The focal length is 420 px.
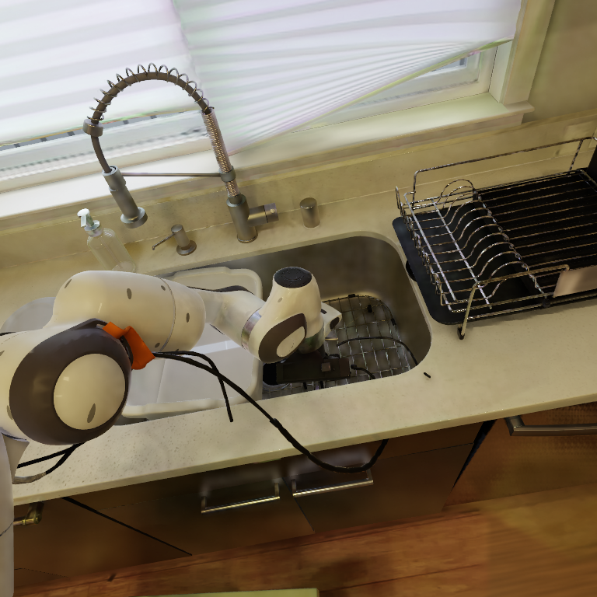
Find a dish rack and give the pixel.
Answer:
(479, 250)

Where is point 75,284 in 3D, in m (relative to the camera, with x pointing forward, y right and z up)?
(0.465, -0.248, 0.016)

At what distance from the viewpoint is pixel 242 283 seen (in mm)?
1059

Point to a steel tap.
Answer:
(235,201)

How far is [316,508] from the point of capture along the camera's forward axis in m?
1.111

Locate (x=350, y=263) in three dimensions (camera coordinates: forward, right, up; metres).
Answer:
(1.110, 0.137, 0.094)

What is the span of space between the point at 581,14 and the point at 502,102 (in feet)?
0.658

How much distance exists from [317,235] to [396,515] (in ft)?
2.949

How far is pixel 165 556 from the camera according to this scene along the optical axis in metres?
1.318

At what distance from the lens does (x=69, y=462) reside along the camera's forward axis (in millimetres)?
756

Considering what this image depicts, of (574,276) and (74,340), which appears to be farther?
(574,276)

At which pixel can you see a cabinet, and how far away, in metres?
(270, 517), 1.114 metres

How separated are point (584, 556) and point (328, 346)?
106.6cm

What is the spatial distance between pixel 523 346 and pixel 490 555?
3.073ft

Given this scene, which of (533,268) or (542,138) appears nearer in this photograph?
(533,268)

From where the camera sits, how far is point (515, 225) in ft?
2.796

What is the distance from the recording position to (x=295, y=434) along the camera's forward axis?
2.378 feet

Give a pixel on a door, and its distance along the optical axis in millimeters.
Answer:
(394,499), 1131 millimeters

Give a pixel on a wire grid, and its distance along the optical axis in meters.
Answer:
[370, 306], 1.141 meters

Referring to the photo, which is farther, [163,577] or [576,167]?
[163,577]

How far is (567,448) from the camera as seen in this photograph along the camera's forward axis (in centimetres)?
95.4

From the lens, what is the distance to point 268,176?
3.416ft
